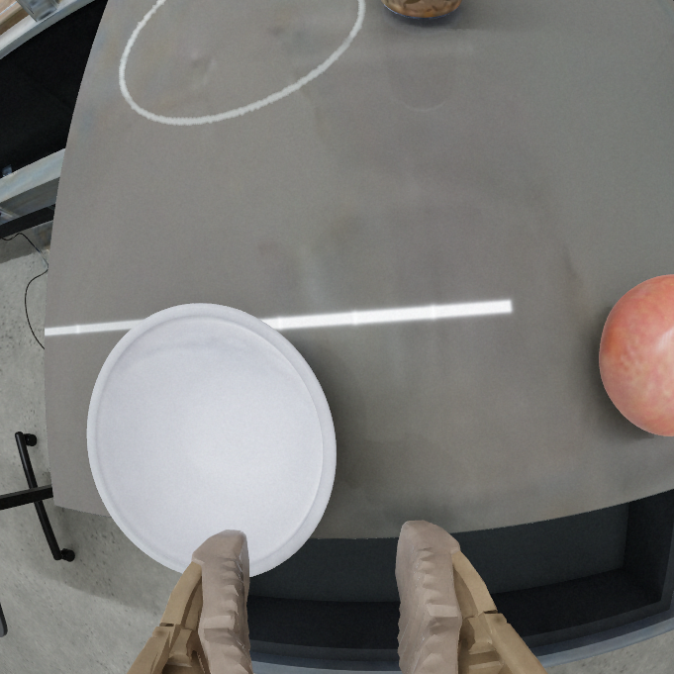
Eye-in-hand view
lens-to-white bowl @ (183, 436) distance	22.3 cm
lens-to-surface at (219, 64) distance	26.8 cm
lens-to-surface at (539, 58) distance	22.7 cm
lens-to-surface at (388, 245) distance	23.2 cm
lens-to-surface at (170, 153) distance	26.5 cm
